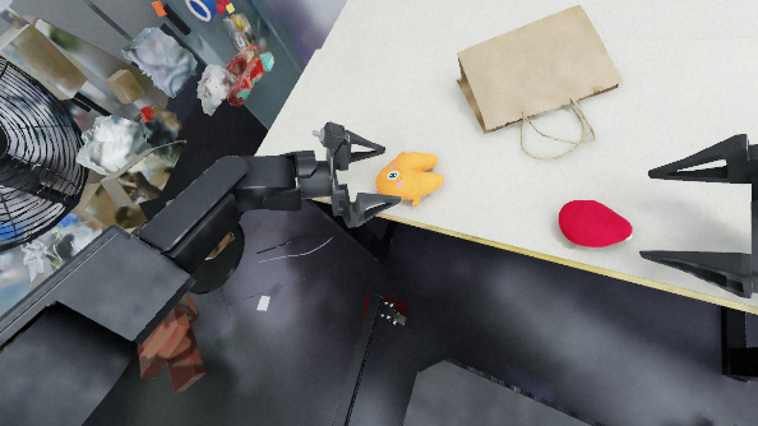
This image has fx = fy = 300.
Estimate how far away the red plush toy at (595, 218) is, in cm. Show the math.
True size ≈ 6.0 cm
Endpoints: (595, 200), (595, 247)
Apparent size = 247 − 200 = 47 px
Depth = focal length × true size / apparent size = 300 × 6.0 / 47 = 38.3 cm
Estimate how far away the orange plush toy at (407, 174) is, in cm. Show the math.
True size ≈ 8.1 cm
Endpoints: (393, 159), (426, 195)
Apparent size = √((426 − 393)² + (195 − 159)²) = 49 px
Depth = focal length × true size / apparent size = 300 × 8.1 / 49 = 49.6 cm
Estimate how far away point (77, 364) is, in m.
0.26
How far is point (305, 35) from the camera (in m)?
1.34
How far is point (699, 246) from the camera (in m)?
0.35
